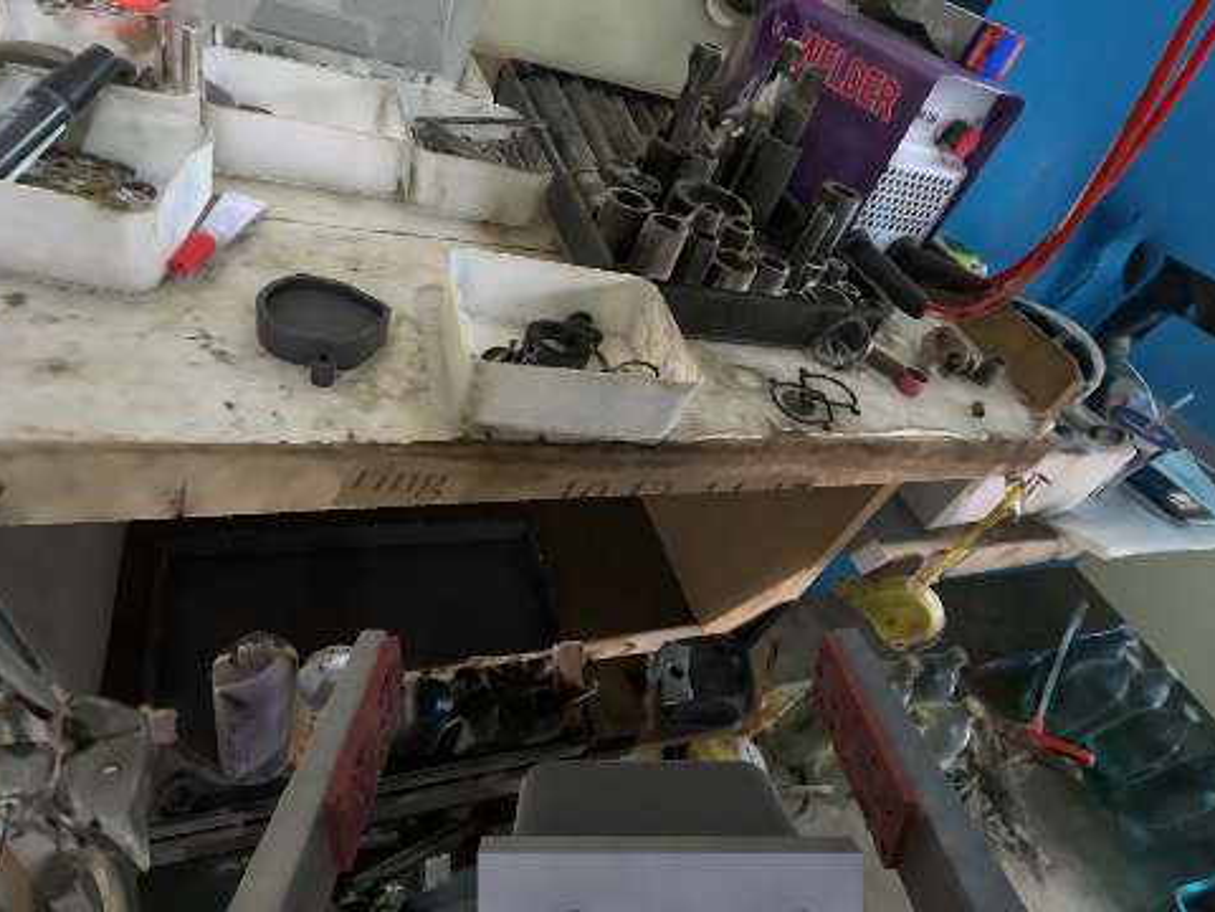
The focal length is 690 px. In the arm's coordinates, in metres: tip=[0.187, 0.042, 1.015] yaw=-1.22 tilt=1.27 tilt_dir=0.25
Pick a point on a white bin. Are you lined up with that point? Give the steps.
White bin: at (44, 231)
Going straight down, the gripper lands: below the image
Gap right in the image ≈ -0.214 m
Gap up in the image ≈ 0.187 m
Image right, in the arm's axes = (cos(yaw), sin(yaw)) = (cos(-1.22), sin(-1.22)) = (0.344, -0.939)
Image up, in the arm's axes = (-sin(yaw), cos(yaw)) = (0.939, 0.344)
Move = gap right * image right + gap up * image up = -0.214 * (0.344, -0.939) + 0.187 * (0.939, 0.344) = (0.102, 0.265) m
Target = tip + move = (0.187, 0.042) + (0.102, 0.265) = (0.289, 0.307) m
Distance to move = sqrt(0.102^2 + 0.265^2) = 0.284 m
Lined up (within 0.02 m)? 0.284 >= 0.02, so no
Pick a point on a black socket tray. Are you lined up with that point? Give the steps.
Black socket tray: at (753, 320)
Going straight down, the gripper lands: below the image
Gap right in the image ≈ 0.129 m
Gap up in the image ≈ 0.297 m
Image right, in the arm's axes = (cos(yaw), sin(yaw)) = (cos(-1.22), sin(-1.22)) = (0.344, -0.939)
Image up, in the arm's axes = (-sin(yaw), cos(yaw)) = (0.939, 0.344)
Move = gap right * image right + gap up * image up = 0.129 * (0.344, -0.939) + 0.297 * (0.939, 0.344) = (0.323, -0.019) m
Target = tip + move = (0.187, 0.042) + (0.323, -0.019) = (0.510, 0.023) m
Distance to move = sqrt(0.323^2 + (-0.019)^2) = 0.324 m
Lined up (within 0.02 m)? 0.324 >= 0.02, so no
